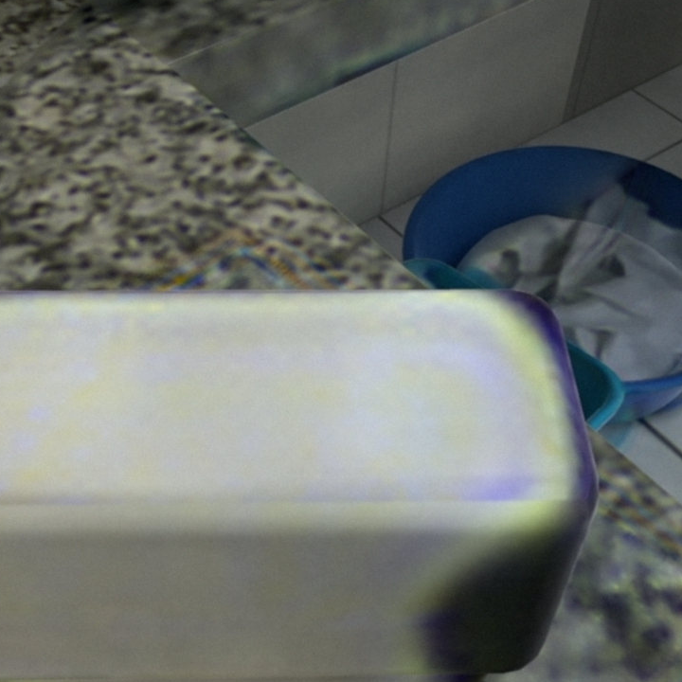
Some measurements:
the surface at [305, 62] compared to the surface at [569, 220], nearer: surface at [305, 62]
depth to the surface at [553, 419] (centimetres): 6.4
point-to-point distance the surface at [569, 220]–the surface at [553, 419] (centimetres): 132.8
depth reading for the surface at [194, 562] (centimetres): 6.2
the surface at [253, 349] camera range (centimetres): 6.6
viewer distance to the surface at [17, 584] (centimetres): 6.3
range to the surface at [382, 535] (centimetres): 6.1
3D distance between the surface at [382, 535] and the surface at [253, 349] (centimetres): 1.3
